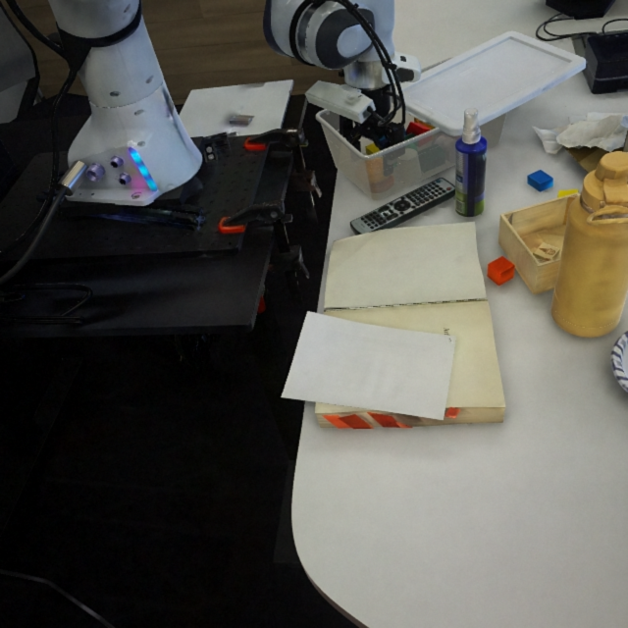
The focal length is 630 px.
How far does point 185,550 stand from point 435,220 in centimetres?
103.2

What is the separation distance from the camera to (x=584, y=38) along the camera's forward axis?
145.5 centimetres

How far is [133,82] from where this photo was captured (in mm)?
852

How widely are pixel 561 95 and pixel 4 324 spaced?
1.153m

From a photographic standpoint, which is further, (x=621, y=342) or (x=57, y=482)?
(x=57, y=482)

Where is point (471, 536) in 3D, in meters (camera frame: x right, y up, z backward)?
(0.182, -0.256, -0.722)

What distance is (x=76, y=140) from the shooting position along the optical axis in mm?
952

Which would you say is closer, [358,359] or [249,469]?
[358,359]

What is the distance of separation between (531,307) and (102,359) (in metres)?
1.527

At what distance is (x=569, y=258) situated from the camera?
81.2 cm

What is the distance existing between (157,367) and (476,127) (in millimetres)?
1344

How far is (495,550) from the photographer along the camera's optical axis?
0.706 m

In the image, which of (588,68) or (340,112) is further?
(588,68)

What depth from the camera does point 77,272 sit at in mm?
936

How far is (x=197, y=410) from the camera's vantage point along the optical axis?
1855 millimetres

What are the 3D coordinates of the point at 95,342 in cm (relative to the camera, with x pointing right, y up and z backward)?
(-74.0, -9.8, -212.1)

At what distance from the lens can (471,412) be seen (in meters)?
0.804

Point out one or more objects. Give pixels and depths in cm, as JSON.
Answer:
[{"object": "white paper", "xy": [414, 367], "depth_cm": 84.4}, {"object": "remote control", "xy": [446, 190], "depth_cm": 112.9}, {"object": "open book", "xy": [380, 257], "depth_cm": 100.8}, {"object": "white bin lid", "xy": [503, 79], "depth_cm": 117.6}, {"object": "crumpled paper towel", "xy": [612, 134], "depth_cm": 105.6}]
